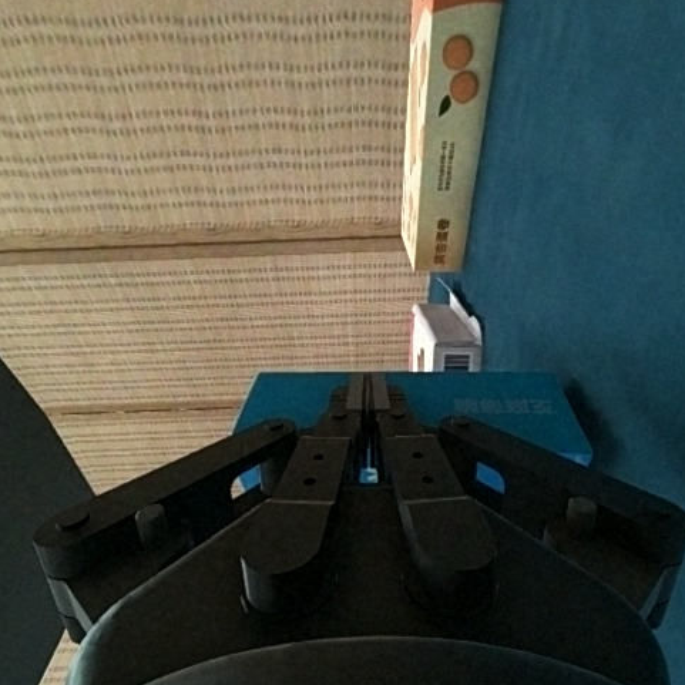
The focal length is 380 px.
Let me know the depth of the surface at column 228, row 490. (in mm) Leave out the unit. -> 92
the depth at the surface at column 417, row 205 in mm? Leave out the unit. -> 310
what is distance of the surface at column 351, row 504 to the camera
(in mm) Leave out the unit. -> 75
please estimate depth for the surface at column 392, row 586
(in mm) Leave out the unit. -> 56
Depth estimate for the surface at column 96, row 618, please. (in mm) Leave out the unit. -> 62
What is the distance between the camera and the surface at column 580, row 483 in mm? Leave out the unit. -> 76
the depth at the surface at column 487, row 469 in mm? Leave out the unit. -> 140
